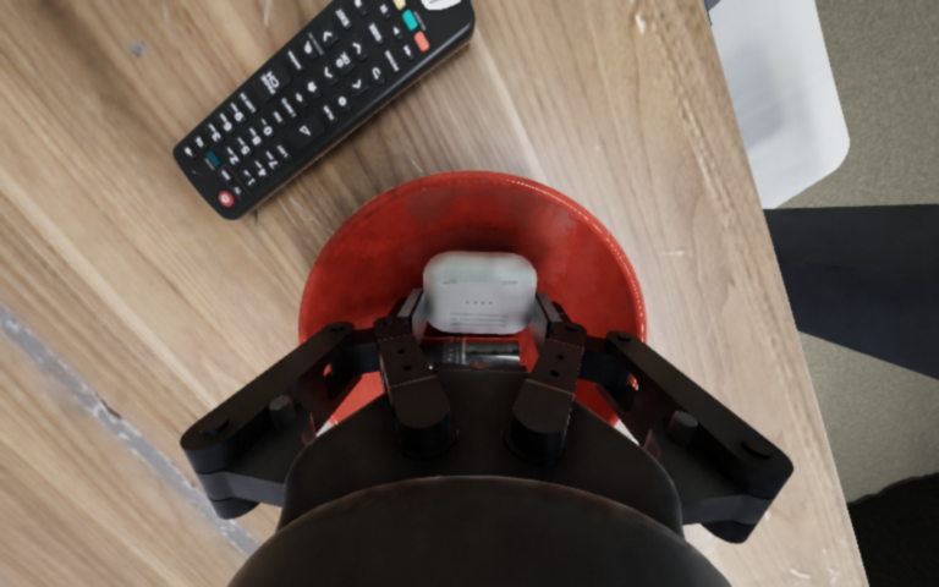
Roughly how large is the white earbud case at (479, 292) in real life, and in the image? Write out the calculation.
Physical size ~ 5.7 cm
Edge pixels: (424, 290), (535, 294)
Apparent size = sqrt((535 - 424)**2 + (294 - 290)**2) = 111 px
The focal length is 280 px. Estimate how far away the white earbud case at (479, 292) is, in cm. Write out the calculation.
Depth = focal length * physical size / apparent size = 280 * 5.7 / 111 = 14.4 cm
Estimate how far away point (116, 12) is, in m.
0.145
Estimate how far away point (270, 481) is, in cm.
6.1
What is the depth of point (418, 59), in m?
0.130
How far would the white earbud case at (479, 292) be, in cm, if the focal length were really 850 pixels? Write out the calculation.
Depth = focal length * physical size / apparent size = 850 * 5.7 / 111 = 43.6 cm
